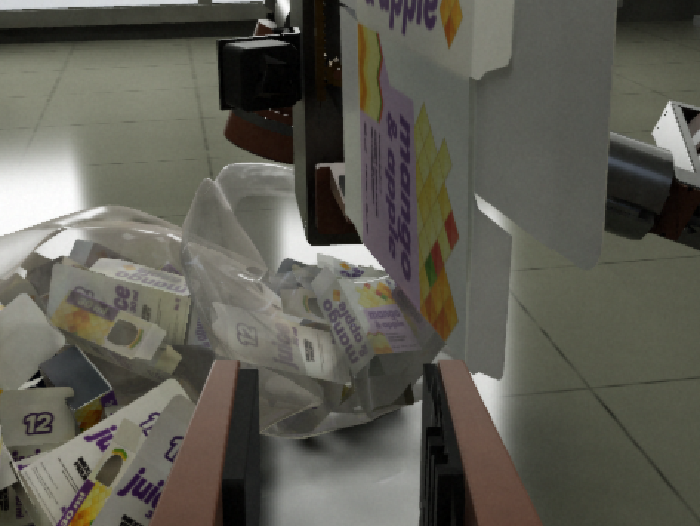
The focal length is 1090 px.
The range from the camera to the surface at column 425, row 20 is 24.9cm.
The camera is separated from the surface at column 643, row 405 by 125.6cm.
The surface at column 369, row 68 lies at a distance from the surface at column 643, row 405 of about 103.3cm.
